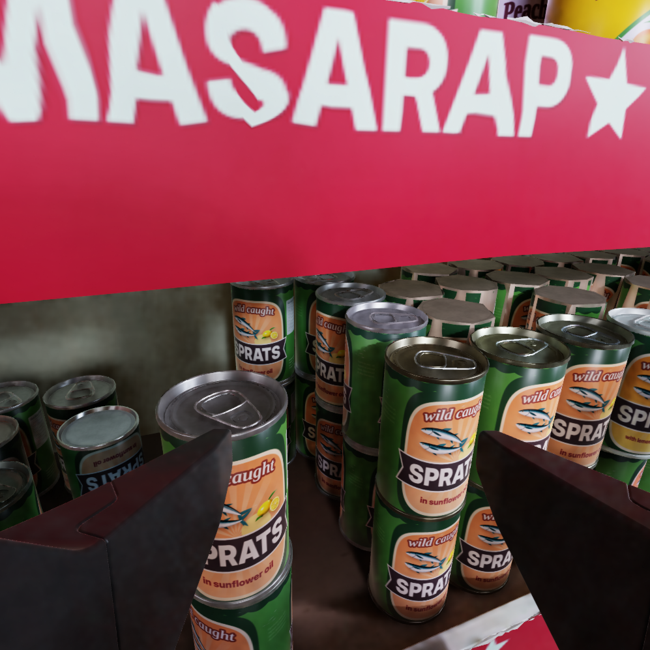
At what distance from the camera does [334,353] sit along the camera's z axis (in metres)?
0.321

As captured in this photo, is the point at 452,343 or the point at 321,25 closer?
the point at 321,25

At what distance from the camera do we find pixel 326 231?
11.5 cm

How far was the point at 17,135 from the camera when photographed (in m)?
0.085

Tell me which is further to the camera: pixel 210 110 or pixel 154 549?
pixel 210 110

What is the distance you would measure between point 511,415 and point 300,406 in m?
0.214

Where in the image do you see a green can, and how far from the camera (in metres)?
(444, 400), 0.206 metres

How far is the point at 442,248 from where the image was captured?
131 mm

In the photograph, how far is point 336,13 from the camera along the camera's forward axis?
0.098 m

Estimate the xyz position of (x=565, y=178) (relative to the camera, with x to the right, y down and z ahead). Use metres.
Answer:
(0.077, -0.047, 0.139)

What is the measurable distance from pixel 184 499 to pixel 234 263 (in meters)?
0.057

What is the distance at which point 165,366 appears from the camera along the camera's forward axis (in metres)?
0.433

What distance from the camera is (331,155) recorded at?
0.109 m

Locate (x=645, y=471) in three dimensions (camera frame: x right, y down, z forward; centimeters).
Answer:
(24.7, 11.3, 33.2)

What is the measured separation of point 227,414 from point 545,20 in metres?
0.209

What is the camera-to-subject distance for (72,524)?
5.7 centimetres

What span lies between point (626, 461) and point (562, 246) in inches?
8.97

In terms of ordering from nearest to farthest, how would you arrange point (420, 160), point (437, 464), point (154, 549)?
point (154, 549), point (420, 160), point (437, 464)
